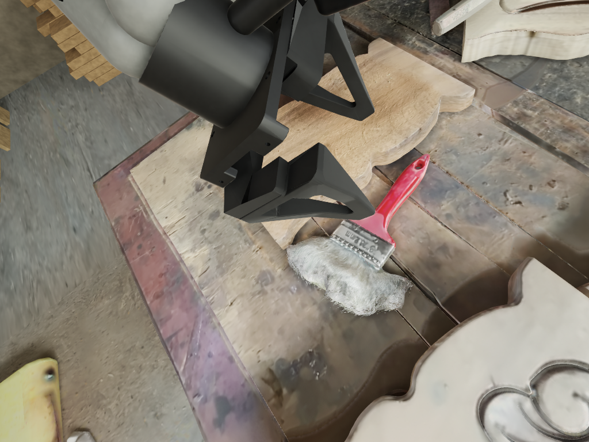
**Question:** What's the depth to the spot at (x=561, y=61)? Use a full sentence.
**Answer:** The range from the camera to the spot at (x=561, y=61) is 457 millimetres.

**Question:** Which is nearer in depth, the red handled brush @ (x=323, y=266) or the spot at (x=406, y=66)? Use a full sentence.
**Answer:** Of the red handled brush @ (x=323, y=266) and the spot at (x=406, y=66), the lower depth value goes to the red handled brush @ (x=323, y=266).

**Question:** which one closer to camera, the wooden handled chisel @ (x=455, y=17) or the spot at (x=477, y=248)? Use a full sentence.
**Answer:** Measured from the camera, the closer of the wooden handled chisel @ (x=455, y=17) and the spot at (x=477, y=248) is the spot at (x=477, y=248).

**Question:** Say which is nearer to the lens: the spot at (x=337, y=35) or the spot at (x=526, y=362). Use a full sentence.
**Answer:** For the spot at (x=337, y=35) versus the spot at (x=526, y=362), closer to the camera is the spot at (x=337, y=35).

